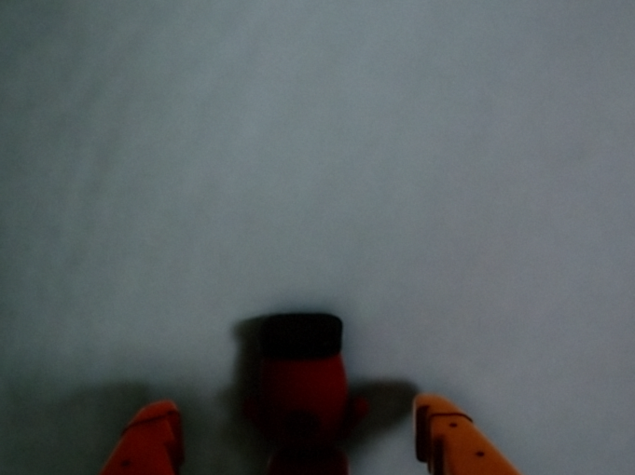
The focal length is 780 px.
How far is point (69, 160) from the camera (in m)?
0.151
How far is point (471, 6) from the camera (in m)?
0.137
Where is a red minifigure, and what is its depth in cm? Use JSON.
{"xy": [310, 357], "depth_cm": 15.0}
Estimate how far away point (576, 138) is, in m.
0.144
